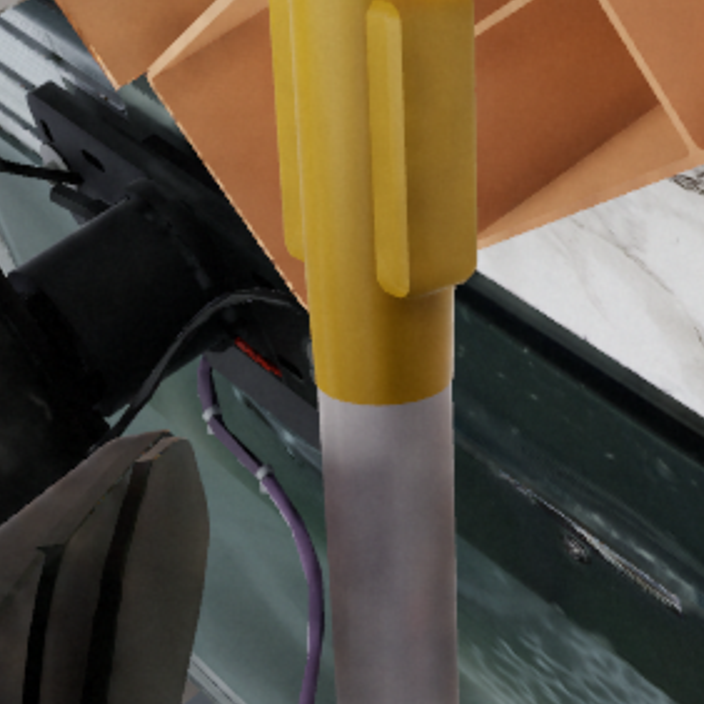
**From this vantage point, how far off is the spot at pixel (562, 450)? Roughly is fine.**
Somewhere near 54 centimetres.

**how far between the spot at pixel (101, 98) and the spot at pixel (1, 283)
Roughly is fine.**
About 12 centimetres, straight-line.

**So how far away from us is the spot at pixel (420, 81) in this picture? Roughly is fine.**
11 centimetres or so.

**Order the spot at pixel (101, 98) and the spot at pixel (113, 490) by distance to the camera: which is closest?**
Going with the spot at pixel (113, 490).

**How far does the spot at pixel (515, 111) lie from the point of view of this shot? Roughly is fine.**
Looks like 32 centimetres.

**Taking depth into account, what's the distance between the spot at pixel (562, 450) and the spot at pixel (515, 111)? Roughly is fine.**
24 centimetres

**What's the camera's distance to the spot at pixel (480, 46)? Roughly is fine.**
It's roughly 32 centimetres from the lens.

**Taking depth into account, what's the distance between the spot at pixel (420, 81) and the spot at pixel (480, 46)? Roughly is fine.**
Just about 21 centimetres.

